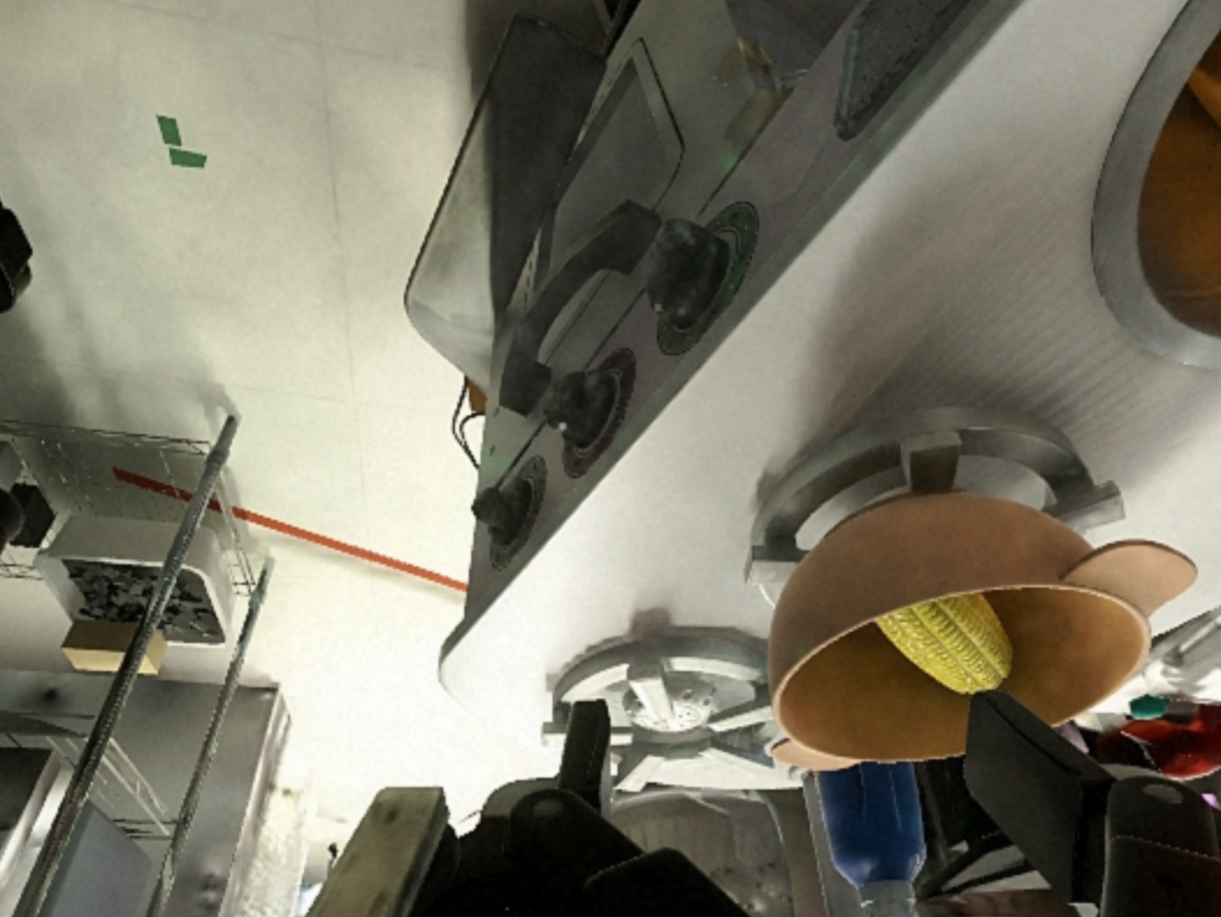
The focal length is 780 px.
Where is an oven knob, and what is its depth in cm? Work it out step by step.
Location: (683, 254)
Edges: (661, 315), (704, 228)
Size in pixels = sqrt((704 - 661)**2 + (315 - 228)**2) = 97 px
Real size ~ 3.3 cm
Distance from the camera = focal length * real size / size in pixels = 780 * 3.3 / 97 = 26.5 cm
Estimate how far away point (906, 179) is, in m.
0.21
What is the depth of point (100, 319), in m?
1.28
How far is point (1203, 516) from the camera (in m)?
0.32
